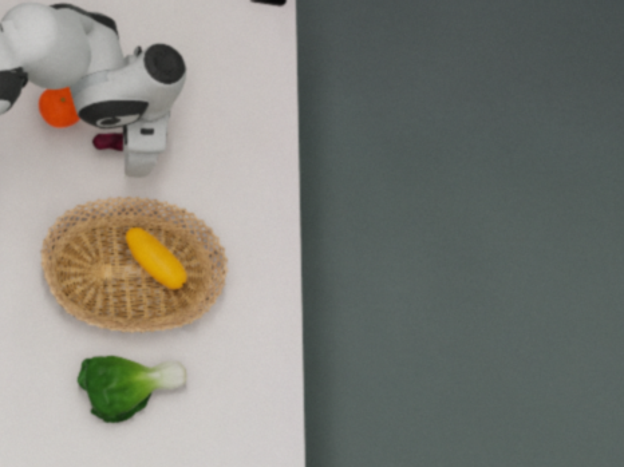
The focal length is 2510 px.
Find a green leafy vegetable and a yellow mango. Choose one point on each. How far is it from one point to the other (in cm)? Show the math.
Green leafy vegetable: at (130, 383), depth ≈ 404.4 cm
Yellow mango: at (151, 248), depth ≈ 412.0 cm
Gap in the image plane ≈ 22.2 cm
Depth gap = 412.0 - 404.4 = 7.6 cm
Total distance = √(gap in the image plane² + depth gap²) = √(22.2² + 7.6²) = 23.5 cm
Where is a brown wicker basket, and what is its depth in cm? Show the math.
Location: (82, 261)
Edge pixels: (41, 264), (226, 264)
Size in the image = 226 - 41 = 185 px
True size ≈ 30.7 cm
Distance from the camera = focal length × true size / size in the image = 2510 × 30.7 / 185 = 416.5 cm
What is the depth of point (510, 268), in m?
5.201
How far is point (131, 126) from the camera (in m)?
4.016
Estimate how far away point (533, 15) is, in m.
5.393
